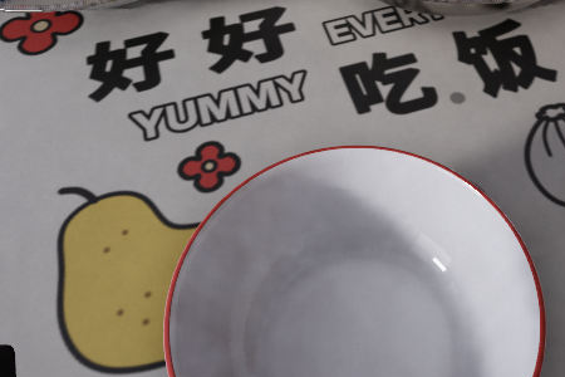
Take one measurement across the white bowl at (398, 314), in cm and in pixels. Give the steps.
Physical size ≈ 8.4 cm
Edge pixels: (163, 331), (546, 331)
Size in pixels = 546 - 163 = 383 px
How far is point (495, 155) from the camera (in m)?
0.21
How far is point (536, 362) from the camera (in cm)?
13.8
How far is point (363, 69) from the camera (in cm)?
24.1
